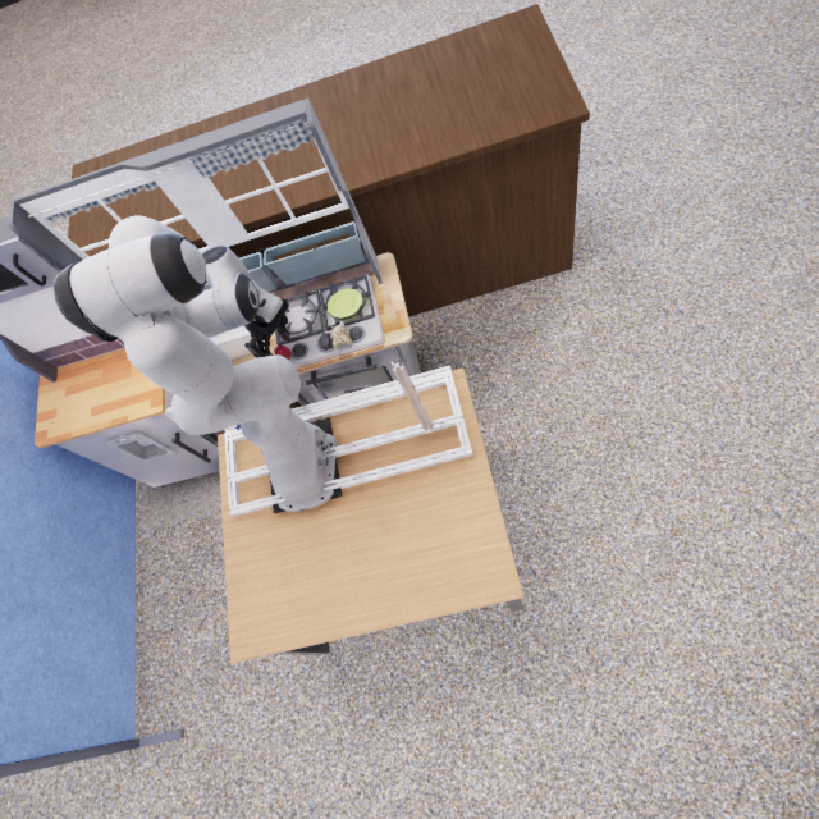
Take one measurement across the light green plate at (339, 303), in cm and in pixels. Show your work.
Physical span ≈ 9.2 cm
Opposite edges: (327, 303), (360, 303)
Span in the image = 360 − 327 = 33 px
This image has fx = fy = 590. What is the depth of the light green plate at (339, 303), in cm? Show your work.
Depth = focal length × physical span / span in the image = 590 × 9.2 / 33 = 164.5 cm
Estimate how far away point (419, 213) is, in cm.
170.9
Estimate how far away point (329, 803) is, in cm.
162.7
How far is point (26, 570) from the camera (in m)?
1.547
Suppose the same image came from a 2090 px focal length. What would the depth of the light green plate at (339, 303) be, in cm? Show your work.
Depth = focal length × physical span / span in the image = 2090 × 9.2 / 33 = 582.7 cm
